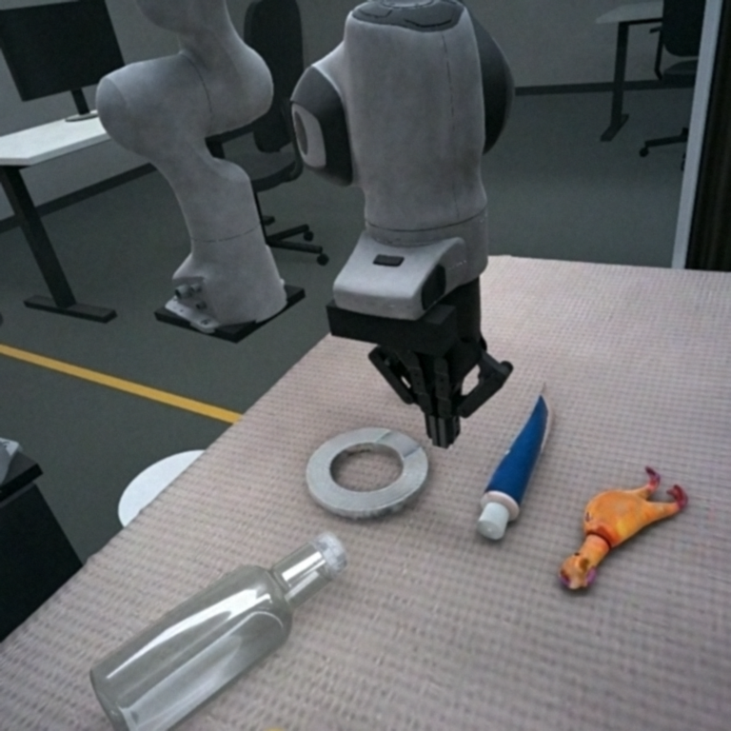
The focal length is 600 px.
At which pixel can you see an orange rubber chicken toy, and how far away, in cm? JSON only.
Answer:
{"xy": [612, 527], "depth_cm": 51.8}

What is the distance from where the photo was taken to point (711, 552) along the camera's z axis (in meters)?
0.515

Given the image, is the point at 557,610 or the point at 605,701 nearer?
the point at 605,701

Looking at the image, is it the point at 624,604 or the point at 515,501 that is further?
the point at 515,501

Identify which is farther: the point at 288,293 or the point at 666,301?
the point at 288,293

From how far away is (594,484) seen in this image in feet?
1.962

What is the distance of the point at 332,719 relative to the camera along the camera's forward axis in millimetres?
440

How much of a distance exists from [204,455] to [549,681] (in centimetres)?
44.7

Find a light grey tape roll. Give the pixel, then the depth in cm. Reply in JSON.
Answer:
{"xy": [417, 466], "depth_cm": 63.4}

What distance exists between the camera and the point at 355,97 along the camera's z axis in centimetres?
38.0

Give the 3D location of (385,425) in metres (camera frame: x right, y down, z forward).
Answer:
(0.024, 0.072, 0.720)

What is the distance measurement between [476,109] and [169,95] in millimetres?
551

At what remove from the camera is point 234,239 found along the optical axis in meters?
0.912

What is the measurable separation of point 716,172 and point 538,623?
0.982m

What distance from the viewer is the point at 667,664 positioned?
17.35 inches

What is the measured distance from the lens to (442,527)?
577 millimetres

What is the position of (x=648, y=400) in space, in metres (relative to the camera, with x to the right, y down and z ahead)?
(0.326, 0.040, 0.695)

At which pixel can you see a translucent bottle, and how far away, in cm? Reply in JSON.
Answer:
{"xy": [261, 621], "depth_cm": 46.2}

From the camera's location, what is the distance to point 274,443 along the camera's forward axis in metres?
0.721

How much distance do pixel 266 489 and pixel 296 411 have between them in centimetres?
13.9
